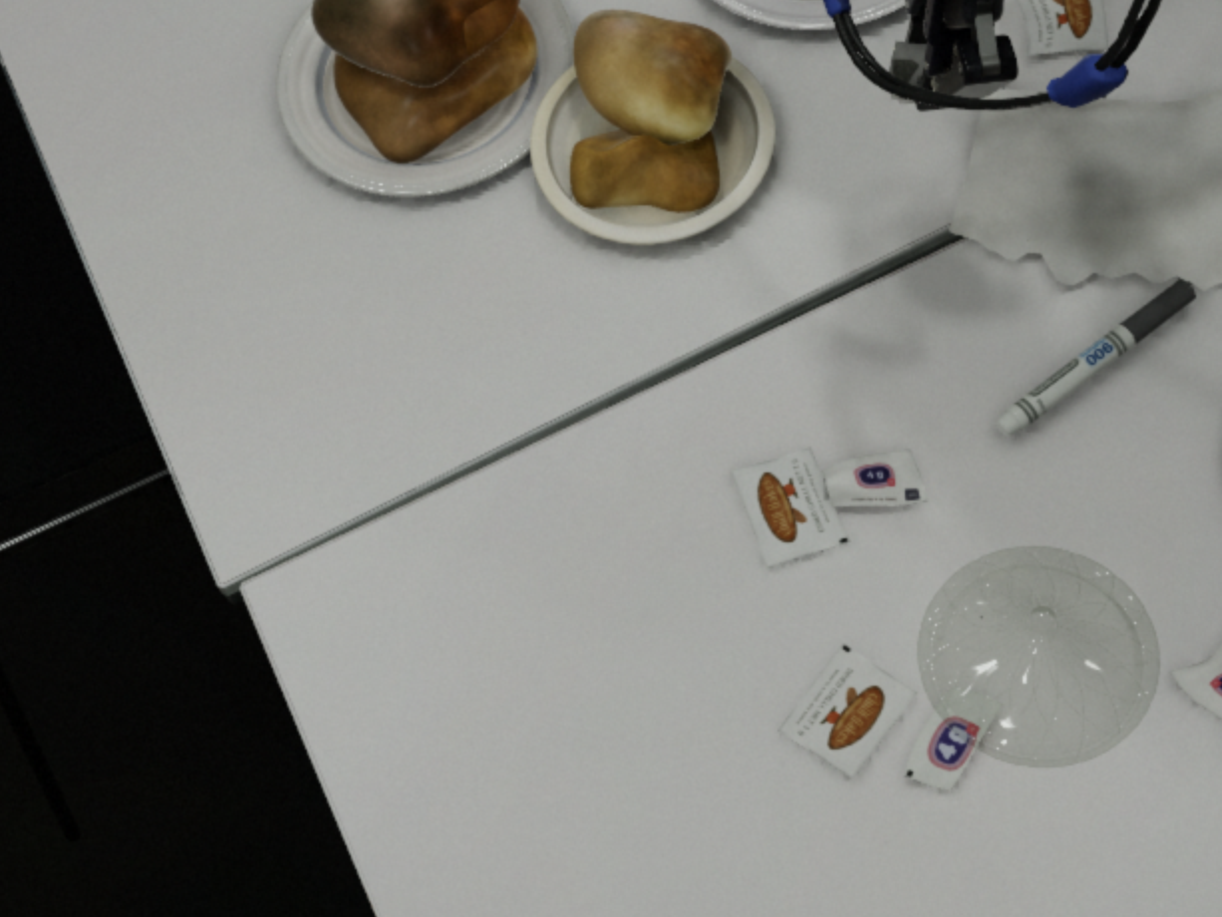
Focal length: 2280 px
### 0.2m wide hole, the clear round glassware pass or not
yes

### How far would I have to move to get from the small golden bread near (628, 80) to the clear round glassware near (1003, 686) in a straight line (m)? Round it.
About 0.4m.

### Find the depth of the small golden bread near (628, 80). (Unit: m) Round it.
1.3m.

